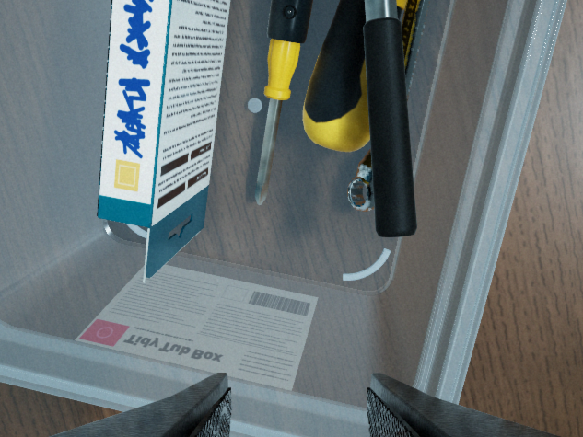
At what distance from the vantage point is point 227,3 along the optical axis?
0.894 feet

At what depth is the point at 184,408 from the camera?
0.350 feet

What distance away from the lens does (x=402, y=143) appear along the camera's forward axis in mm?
231

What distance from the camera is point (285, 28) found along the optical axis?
0.860 feet

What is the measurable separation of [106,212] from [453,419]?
0.16 metres

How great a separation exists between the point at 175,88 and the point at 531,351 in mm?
206

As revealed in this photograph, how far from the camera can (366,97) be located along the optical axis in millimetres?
252

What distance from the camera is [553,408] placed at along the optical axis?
0.31 metres

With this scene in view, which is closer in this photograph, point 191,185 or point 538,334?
point 191,185

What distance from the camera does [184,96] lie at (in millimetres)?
237

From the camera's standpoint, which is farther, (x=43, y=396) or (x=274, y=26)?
(x=43, y=396)

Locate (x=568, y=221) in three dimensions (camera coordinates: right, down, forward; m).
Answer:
(0.124, 0.001, 0.285)

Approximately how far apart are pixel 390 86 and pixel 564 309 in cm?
14.5

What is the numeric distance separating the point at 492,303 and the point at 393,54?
135 millimetres

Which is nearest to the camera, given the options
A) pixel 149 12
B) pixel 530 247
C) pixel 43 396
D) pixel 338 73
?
pixel 149 12

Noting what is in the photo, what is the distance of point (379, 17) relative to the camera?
0.23 metres

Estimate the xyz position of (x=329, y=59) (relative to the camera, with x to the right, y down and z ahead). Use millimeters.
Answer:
(15, -64, 253)
